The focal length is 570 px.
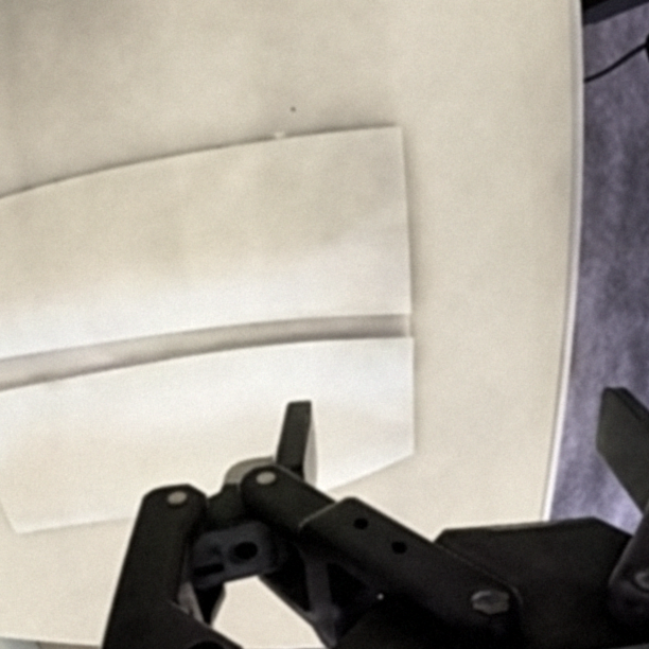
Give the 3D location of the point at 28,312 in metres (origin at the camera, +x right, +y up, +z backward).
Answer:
(-0.136, 0.009, -0.239)

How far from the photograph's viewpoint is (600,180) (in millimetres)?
1044

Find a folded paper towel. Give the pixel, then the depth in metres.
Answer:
(235, 294), 0.237 metres

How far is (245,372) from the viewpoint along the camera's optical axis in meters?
0.250

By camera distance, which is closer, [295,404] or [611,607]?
[611,607]

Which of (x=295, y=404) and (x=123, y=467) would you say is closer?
(x=295, y=404)

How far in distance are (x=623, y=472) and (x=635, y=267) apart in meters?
1.133

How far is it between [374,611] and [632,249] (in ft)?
3.970

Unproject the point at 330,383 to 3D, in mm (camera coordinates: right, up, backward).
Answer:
(3, -26, -253)

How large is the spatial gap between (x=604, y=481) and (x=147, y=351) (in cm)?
132.6

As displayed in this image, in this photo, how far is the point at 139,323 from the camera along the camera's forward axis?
24.2cm

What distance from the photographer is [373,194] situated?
225 millimetres

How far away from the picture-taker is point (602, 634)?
0.218 ft

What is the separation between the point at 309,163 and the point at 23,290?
0.454 ft

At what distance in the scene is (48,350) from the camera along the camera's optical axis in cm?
24.7

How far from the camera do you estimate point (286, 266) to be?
0.762 ft

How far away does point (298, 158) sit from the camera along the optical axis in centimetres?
22.3
